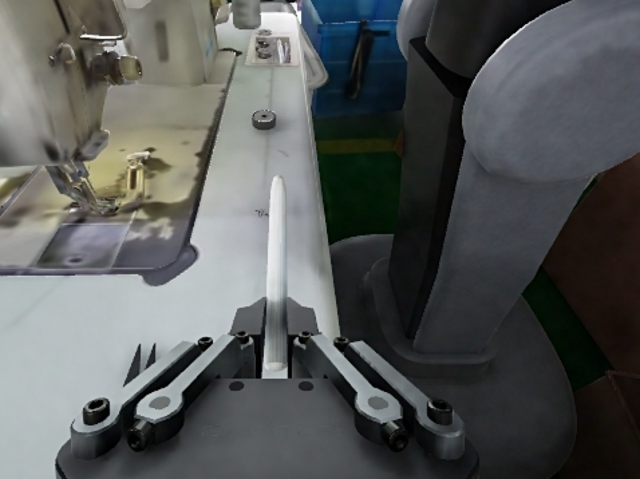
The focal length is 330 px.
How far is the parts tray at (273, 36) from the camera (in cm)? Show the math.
True size: about 9.0 cm
Opposite edges: (249, 48), (297, 48)
Size in pixels = 297 - 249 = 48 px
Distance = focal length * true size / size in pixels = 330 * 9.0 / 48 = 61.9 cm
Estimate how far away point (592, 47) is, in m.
0.197
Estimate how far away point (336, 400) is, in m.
0.088
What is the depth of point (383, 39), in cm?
160.3
